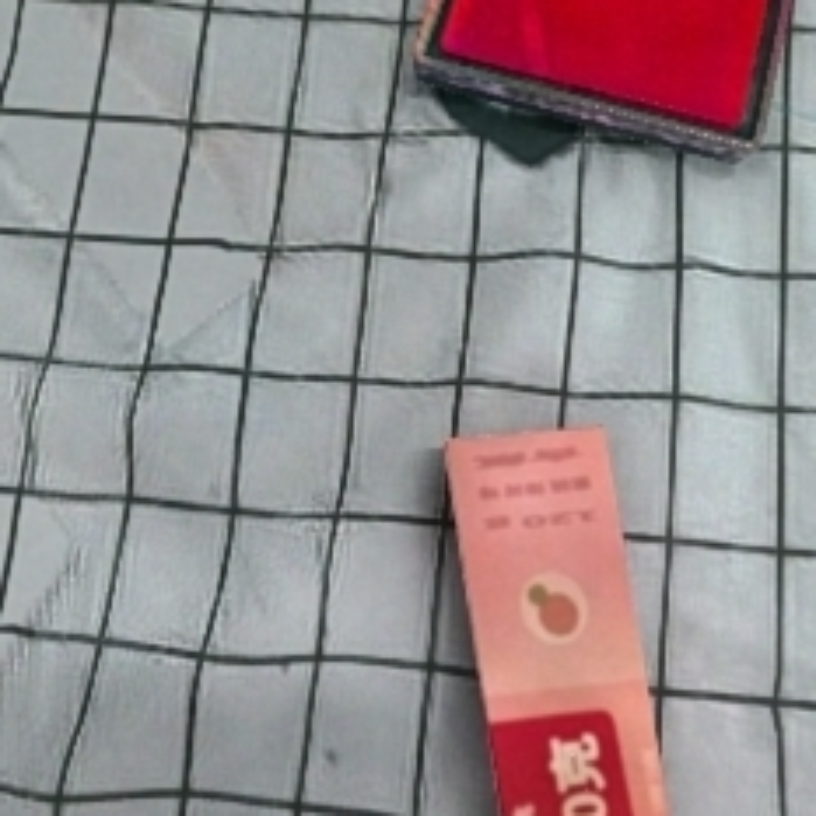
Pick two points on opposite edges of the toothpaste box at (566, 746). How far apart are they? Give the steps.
Actual span ~ 4.7 cm
Opposite edges: (490, 758), (654, 733)
Span in pixels = sqrt((654 - 490)**2 + (758 - 733)**2) = 166 px
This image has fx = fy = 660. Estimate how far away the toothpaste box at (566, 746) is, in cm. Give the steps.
Distance = focal length * actual span / span in pixels = 660 * 4.7 / 166 = 18.7 cm
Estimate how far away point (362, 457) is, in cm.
23.1
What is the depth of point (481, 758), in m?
0.215
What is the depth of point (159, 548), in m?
0.231
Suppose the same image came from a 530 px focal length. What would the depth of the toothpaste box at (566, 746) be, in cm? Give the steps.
Distance = focal length * actual span / span in pixels = 530 * 4.7 / 166 = 15.0 cm
